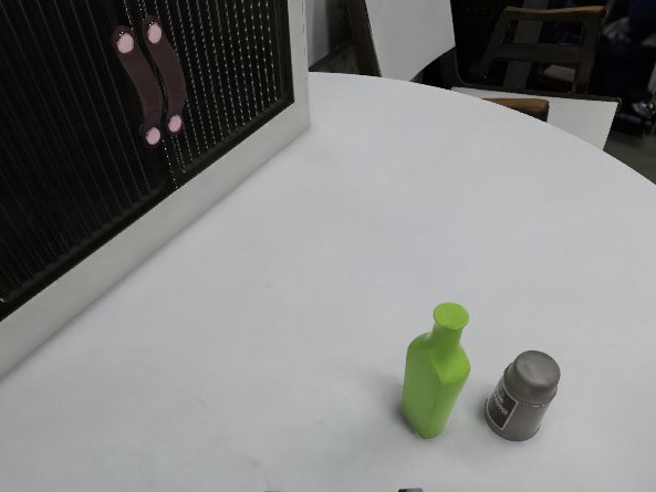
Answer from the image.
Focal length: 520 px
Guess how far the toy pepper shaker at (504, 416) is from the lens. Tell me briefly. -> In this image, the depth of the toy pepper shaker at (504, 416) is roughly 0.359 m.
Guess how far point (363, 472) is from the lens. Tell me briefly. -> In this image, the depth of point (363, 472) is roughly 0.355 m.
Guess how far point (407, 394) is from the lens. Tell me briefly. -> In this image, the depth of point (407, 394) is roughly 0.368 m.
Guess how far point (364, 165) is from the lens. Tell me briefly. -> In this image, the depth of point (364, 165) is roughly 0.631 m.
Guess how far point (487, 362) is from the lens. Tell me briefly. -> In this image, the depth of point (487, 362) is roughly 0.424 m.
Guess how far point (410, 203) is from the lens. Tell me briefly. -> In this image, the depth of point (410, 203) is roughly 0.579 m.
